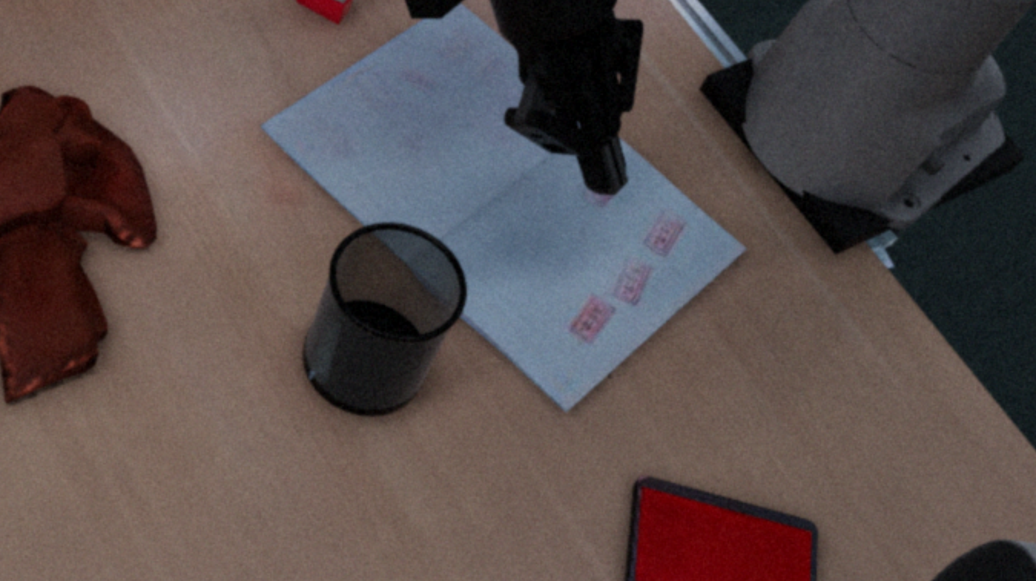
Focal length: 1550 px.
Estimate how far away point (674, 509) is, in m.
1.00
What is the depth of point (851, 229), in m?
1.15
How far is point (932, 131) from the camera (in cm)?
110.1
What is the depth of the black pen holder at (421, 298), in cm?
100.9
